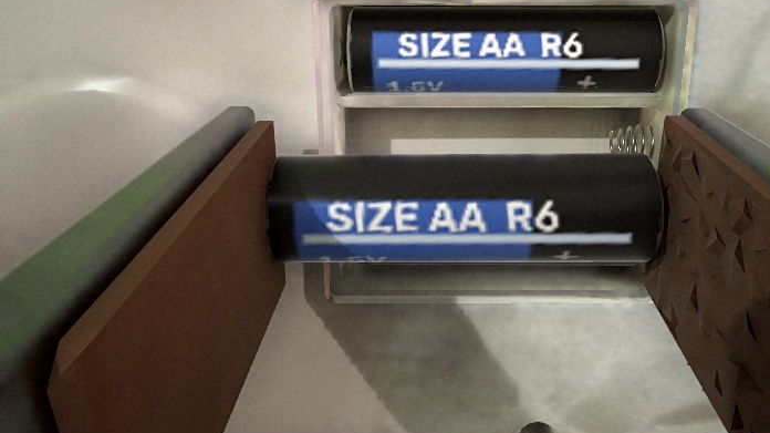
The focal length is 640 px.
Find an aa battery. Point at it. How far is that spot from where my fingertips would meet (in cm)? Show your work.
Where the fingertips would meet: pixel (464, 202), depth ≈ 8.7 cm
Aa battery: pixel (408, 219), depth ≈ 7.8 cm
Ahead = object depth - fingertip depth = 7.8 - 8.7 = -0.9 cm
Right of the fingertips ≈ -0.7 cm
Down from the fingertips ≈ 0.1 cm
Total distance = √(ahead² + right² + down²) = √((-0.9)² + (-0.7)² + 0.1²) = 1.1 cm
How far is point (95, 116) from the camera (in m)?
0.096
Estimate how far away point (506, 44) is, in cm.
9.8
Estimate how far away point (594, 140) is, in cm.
11.5
